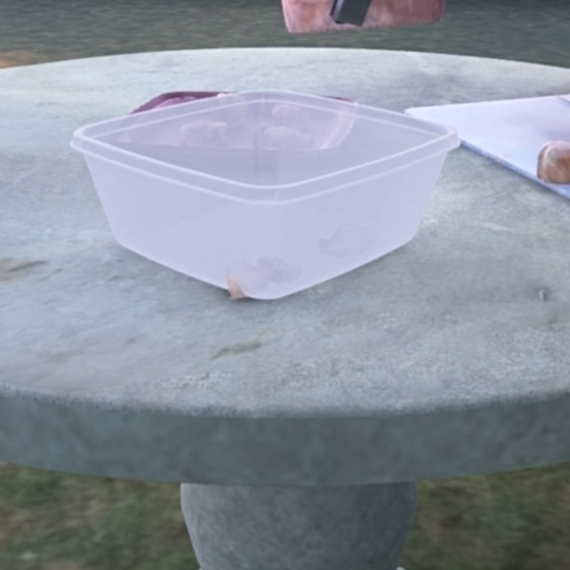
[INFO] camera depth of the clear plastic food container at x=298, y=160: 62.2 centimeters
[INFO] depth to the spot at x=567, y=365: 42.6 centimeters
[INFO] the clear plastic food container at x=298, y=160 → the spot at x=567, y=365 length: 25.4 centimeters
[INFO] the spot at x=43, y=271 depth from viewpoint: 52.6 centimeters
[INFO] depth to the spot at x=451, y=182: 66.6 centimeters
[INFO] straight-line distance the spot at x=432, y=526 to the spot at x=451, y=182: 66.0 centimeters
